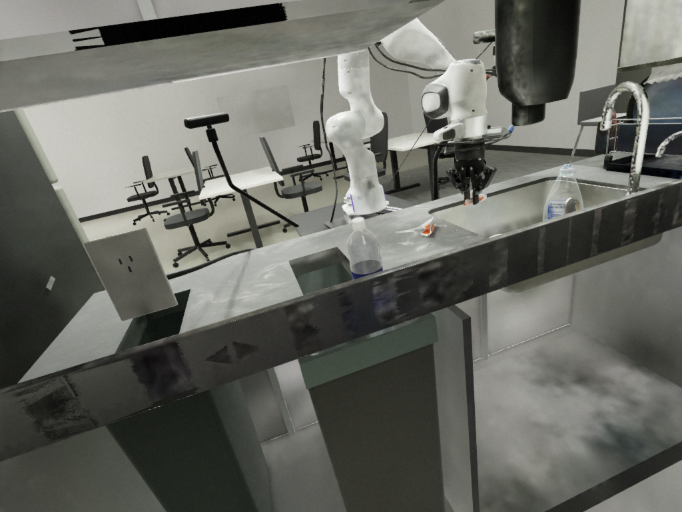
### depth of the surface at (637,180)
Tell me briefly.
Looks like 0.743m.

### What's the depth of the tap spout seen at (642,97) in this frame? Tell me briefly.
Approximately 0.694m.

### Which is the far one, the surface at (254,415) or the surface at (359,345)? Tell me briefly.
Probably the surface at (254,415).

### depth of the surface at (445,217)
Tell me briefly.
Maybe 1.180m.

